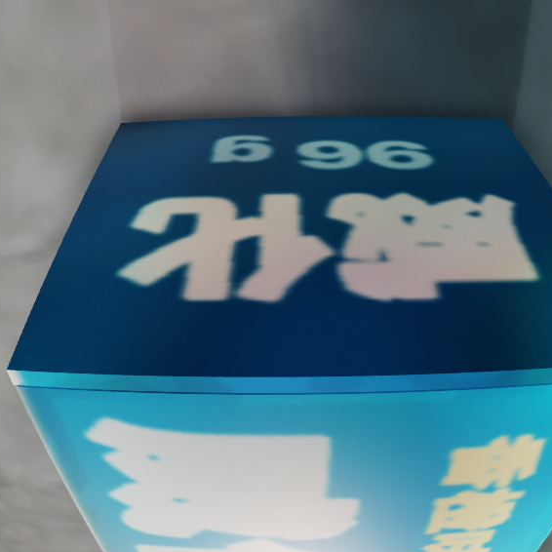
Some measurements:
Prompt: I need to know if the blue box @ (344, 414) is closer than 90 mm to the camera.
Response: Yes

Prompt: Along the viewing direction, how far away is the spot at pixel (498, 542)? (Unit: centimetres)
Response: About 6.0 cm from the camera.

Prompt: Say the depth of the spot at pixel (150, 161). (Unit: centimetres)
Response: Approximately 6.9 cm.

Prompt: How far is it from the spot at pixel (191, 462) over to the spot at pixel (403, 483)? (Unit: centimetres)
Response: roughly 2.0 cm

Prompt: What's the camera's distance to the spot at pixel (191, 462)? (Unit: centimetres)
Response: 5.0 cm.

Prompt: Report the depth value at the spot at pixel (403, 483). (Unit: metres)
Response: About 0.052 m.

